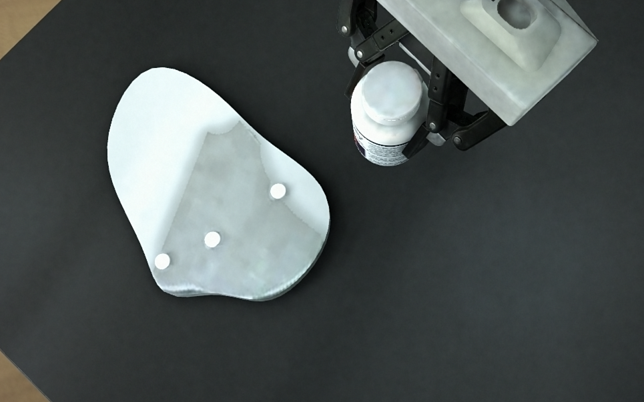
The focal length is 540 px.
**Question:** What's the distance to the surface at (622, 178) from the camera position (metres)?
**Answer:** 0.470 metres

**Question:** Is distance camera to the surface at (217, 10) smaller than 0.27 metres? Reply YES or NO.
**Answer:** NO

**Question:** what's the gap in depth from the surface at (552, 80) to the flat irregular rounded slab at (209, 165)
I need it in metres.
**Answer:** 0.307 metres

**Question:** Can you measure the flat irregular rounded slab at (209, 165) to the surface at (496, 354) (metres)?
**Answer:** 0.296 metres

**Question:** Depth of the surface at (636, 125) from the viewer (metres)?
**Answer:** 0.483 metres

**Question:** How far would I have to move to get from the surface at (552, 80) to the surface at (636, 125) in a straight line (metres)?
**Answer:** 0.360 metres

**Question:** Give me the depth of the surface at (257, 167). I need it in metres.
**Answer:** 0.489 metres

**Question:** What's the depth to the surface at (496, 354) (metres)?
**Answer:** 0.434 metres

